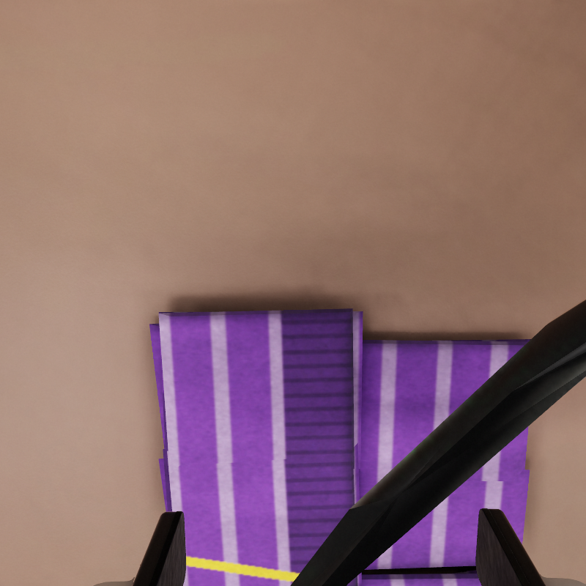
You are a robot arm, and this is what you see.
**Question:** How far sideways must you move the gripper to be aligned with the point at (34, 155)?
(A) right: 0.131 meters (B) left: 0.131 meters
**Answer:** (B)

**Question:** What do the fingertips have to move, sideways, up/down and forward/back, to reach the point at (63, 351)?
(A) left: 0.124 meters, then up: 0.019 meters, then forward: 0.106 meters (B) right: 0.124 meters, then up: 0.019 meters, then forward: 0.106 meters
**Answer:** (A)

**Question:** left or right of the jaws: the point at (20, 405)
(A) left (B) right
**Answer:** (A)

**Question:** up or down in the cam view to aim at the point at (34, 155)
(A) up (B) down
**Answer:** (A)

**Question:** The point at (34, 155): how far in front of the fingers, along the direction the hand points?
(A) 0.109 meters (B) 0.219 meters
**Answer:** (A)

